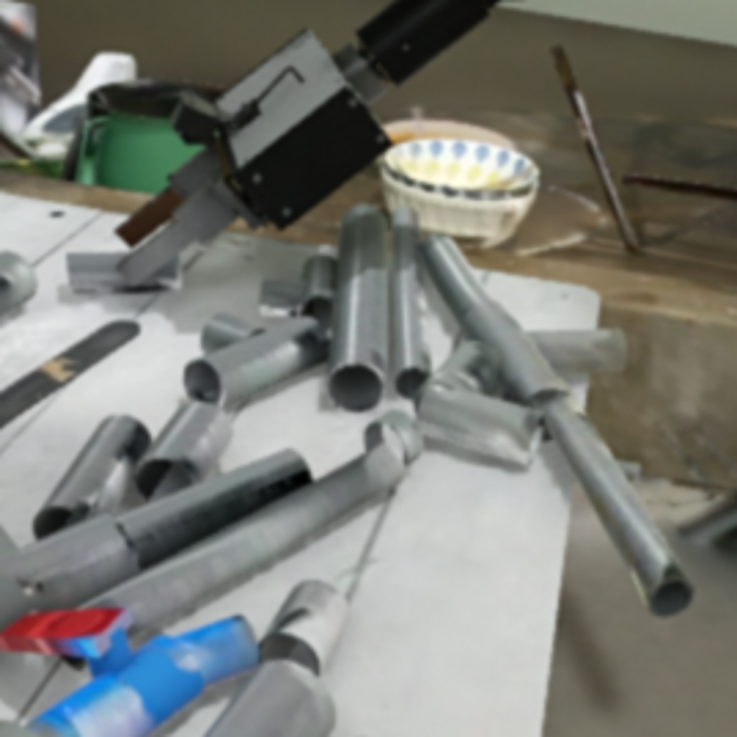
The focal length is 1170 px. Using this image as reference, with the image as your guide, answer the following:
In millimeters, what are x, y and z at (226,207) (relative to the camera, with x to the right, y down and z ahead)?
(-82, -96, 705)

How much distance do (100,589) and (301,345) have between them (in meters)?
0.21

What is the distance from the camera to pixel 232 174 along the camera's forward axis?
0.66 m

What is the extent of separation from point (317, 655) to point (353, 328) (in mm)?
246

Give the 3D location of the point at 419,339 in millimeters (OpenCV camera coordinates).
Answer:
(31, -17, 675)

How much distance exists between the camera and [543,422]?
60.8cm

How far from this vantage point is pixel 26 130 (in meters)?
1.37

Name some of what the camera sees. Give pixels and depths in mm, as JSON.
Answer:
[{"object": "long grey pipe", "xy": [532, 350], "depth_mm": 648}]

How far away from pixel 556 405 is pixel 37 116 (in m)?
0.98

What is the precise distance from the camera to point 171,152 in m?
1.27

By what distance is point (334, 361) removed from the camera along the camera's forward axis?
635 mm

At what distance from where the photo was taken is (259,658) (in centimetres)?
46.0

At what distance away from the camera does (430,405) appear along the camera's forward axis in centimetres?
60.4

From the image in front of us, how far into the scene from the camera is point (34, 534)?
522 millimetres
